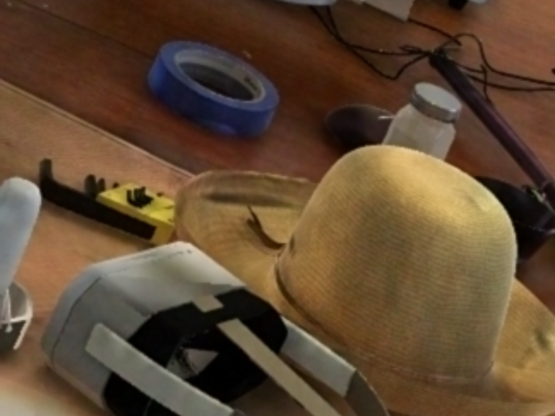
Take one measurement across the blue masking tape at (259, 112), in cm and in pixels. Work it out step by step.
Real size ~ 10.6 cm
Edges: (156, 60), (271, 118)
Size in pixels = sqrt((271 - 156)**2 + (118 - 60)**2) = 129 px
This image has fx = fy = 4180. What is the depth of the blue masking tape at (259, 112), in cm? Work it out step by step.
Distance from the camera = focal length * real size / size in pixels = 4180 * 10.6 / 129 = 343.5 cm
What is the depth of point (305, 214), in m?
3.166
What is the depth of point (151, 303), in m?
2.913
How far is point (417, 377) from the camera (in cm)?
315.4
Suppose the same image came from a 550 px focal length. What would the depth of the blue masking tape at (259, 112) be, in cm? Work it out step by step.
Distance from the camera = focal length * real size / size in pixels = 550 * 10.6 / 129 = 45.2 cm
